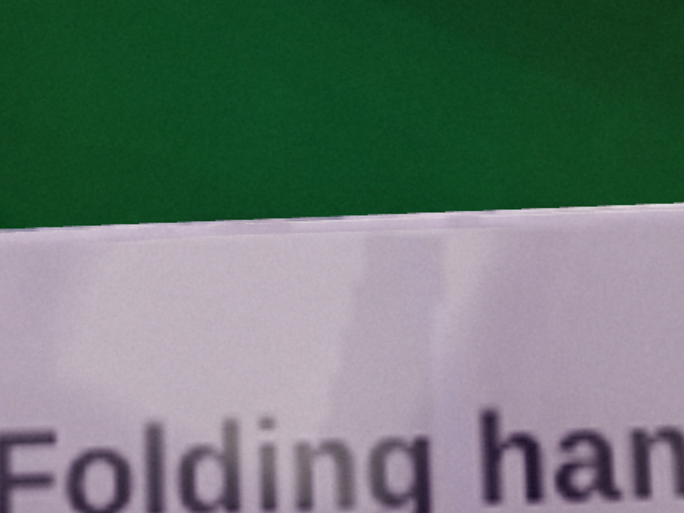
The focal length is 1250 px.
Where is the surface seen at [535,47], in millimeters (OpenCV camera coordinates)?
(30, -32, 192)

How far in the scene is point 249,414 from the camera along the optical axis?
3.38 inches

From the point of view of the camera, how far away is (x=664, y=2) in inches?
7.56

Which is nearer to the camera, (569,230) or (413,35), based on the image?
(569,230)

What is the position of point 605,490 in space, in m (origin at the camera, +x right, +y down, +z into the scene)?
(0.018, 0.016, 0.083)

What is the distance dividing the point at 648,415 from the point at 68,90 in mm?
134

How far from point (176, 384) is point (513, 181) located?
109mm

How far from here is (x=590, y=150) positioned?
7.38 inches

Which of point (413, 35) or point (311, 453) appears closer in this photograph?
point (311, 453)

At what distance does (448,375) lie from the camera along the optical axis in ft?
0.279

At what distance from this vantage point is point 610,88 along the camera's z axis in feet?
0.621

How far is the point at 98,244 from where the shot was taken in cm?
8.8

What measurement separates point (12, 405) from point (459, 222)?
0.109 ft

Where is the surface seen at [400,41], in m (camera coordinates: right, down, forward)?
(0.009, -0.033, 0.194)

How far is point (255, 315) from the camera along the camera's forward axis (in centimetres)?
8.7

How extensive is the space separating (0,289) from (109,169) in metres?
0.107

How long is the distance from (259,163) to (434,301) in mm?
109

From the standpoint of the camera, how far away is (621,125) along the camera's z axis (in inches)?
7.40

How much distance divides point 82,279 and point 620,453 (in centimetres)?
3.9

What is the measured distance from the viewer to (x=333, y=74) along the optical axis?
0.194 meters
